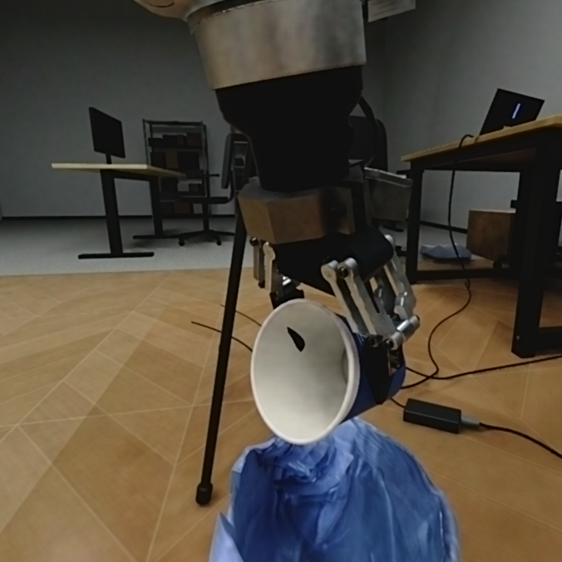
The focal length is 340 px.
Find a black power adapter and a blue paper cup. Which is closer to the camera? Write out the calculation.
Black power adapter: pixel (433, 411), depth ≈ 80.4 cm
Blue paper cup: pixel (331, 382), depth ≈ 28.4 cm
Compare the depths: 28.4 < 80.4
Closer: blue paper cup
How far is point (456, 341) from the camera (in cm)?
124.8
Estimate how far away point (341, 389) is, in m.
0.28
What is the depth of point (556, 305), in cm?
164.1
